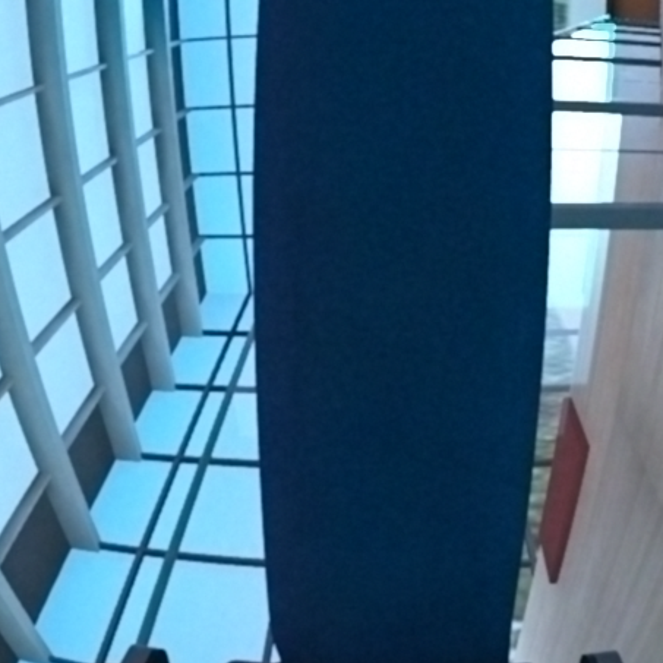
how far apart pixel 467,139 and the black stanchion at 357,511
66 millimeters
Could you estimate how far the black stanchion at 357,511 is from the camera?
112 millimeters
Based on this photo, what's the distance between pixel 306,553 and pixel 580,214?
928 millimeters
